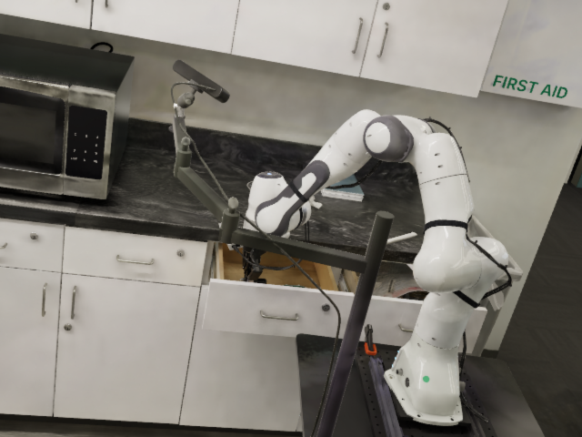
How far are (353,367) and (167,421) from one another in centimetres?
88.9

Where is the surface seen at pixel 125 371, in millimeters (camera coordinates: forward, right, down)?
(2201, -534, 496)

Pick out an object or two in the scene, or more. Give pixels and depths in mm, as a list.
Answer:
- microwave (45, 102): 1836 mm
- kitchen drawer (158, 263): 2040 mm
- cabinet door (115, 336): 2136 mm

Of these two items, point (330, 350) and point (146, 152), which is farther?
point (146, 152)

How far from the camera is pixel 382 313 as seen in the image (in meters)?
1.945

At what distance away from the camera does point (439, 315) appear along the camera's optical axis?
59.78 inches

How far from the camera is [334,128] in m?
2.565

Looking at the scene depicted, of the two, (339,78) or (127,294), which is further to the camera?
(339,78)

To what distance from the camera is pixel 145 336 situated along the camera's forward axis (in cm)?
215.0

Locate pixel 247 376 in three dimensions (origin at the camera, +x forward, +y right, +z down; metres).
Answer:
(2.269, -0.145, 0.529)

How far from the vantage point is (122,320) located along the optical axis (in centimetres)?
211.3

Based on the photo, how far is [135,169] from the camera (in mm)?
2290

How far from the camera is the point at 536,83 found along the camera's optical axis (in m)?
2.414

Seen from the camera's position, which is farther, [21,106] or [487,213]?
[487,213]

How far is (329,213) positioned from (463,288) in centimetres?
85.9

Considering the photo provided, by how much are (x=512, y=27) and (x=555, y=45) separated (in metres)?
0.179

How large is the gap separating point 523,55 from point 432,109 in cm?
38.2

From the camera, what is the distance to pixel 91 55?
2155mm
